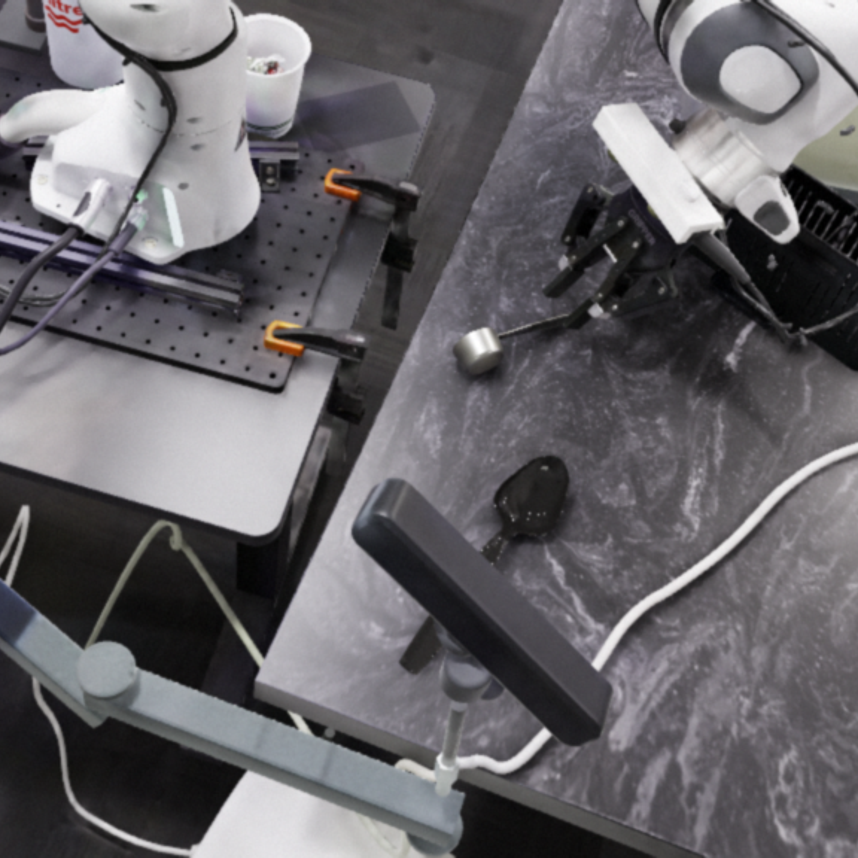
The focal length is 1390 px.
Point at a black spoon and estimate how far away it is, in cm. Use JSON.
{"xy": [544, 495], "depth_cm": 118.5}
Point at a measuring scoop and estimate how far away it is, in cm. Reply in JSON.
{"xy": [481, 353], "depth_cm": 122.6}
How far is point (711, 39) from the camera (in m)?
1.032
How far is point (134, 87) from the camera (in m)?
1.214
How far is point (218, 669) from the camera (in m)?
2.028
